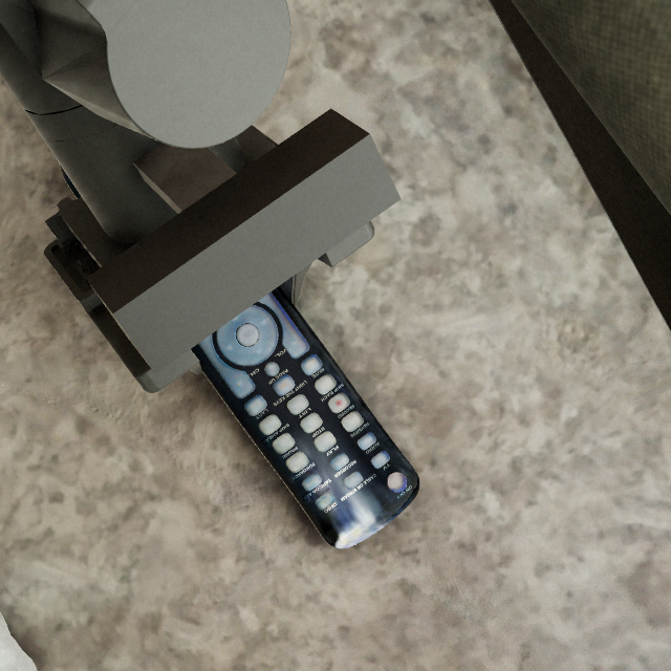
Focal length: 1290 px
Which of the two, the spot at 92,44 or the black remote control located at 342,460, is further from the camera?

the black remote control located at 342,460

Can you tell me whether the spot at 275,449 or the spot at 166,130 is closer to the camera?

the spot at 166,130

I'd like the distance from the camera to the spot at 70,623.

547 mm

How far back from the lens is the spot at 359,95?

587 mm

